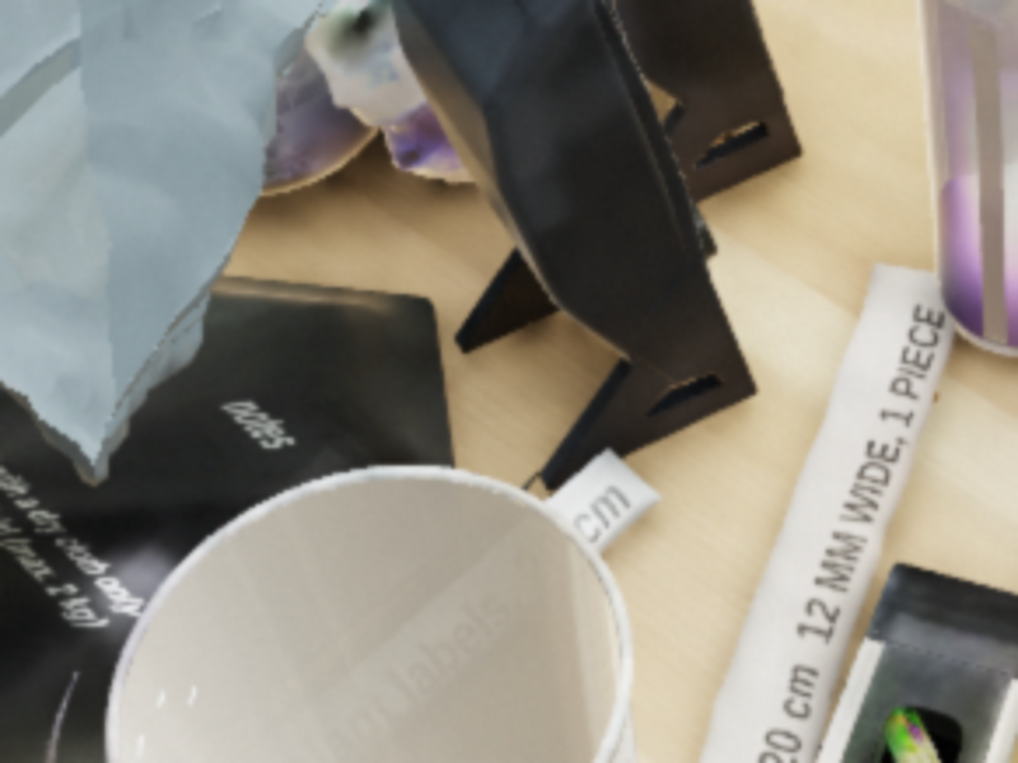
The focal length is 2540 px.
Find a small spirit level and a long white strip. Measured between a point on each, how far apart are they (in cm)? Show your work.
Small spirit level: at (928, 642), depth ~ 59.8 cm
Long white strip: at (806, 652), depth ~ 60.4 cm
Gap in the image plane ~ 2.9 cm
Depth gap = 60.4 - 59.8 = 0.6 cm
Distance = sqrt(gap in the image plane**2 + depth gap**2) = sqrt(2.9**2 + 0.6**2) = 3.0 cm
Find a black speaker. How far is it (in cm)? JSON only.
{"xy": [477, 1], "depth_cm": 55.9}
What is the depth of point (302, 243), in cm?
71.8
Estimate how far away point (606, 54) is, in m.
0.56
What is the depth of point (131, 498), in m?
0.62
